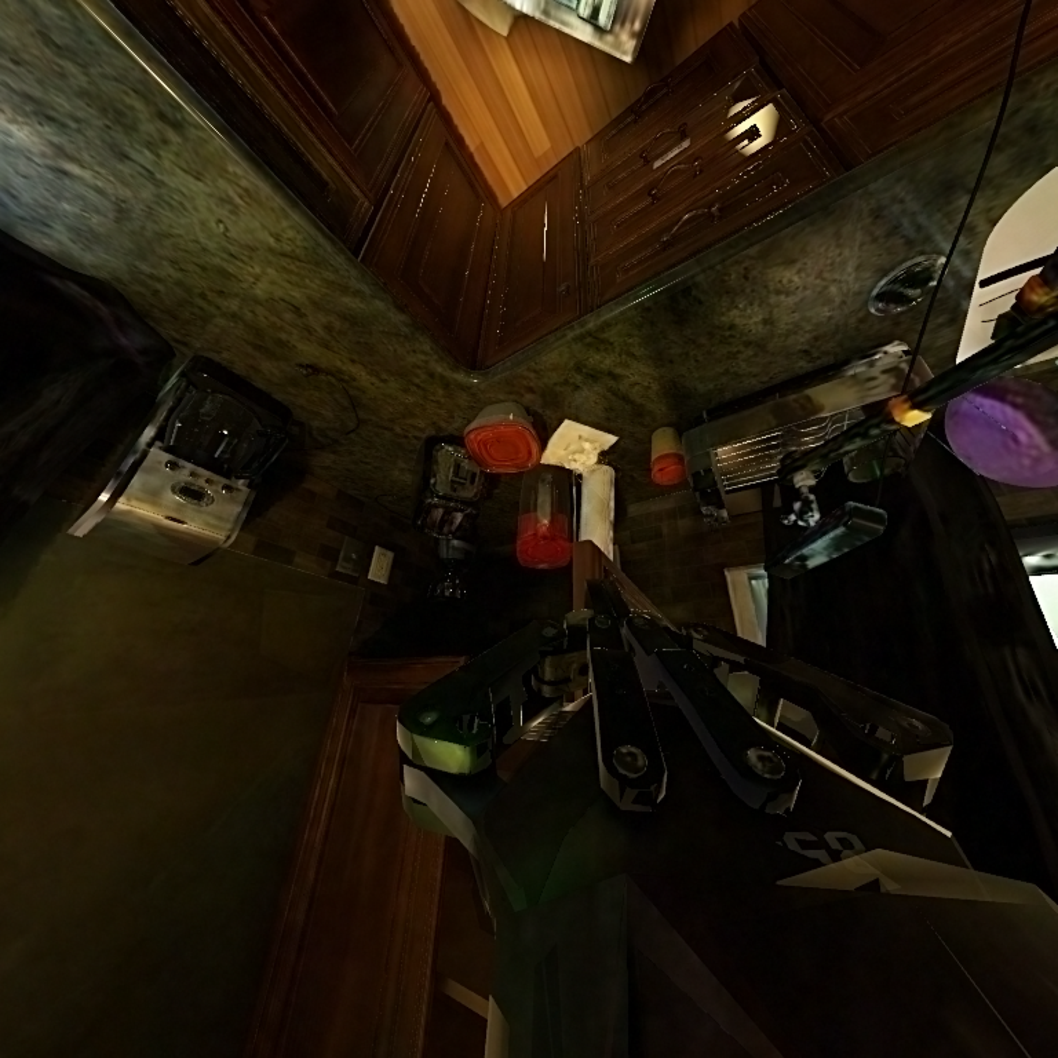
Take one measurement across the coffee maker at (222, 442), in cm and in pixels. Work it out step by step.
True span ≈ 15.6 cm
Endpoints: (210, 472), (239, 405)
Span in pixels = √((239 - 210)² + (472 - 405)²) = 73 px
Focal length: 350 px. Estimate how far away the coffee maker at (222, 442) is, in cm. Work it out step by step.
Depth = focal length × true span / span in pixels = 350 × 15.6 / 73 = 74.8 cm
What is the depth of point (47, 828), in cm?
59.3
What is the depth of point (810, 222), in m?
0.474
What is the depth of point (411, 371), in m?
0.720
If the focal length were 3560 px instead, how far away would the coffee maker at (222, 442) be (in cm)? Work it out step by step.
Depth = focal length × true span / span in pixels = 3560 × 15.6 / 73 = 760.8 cm
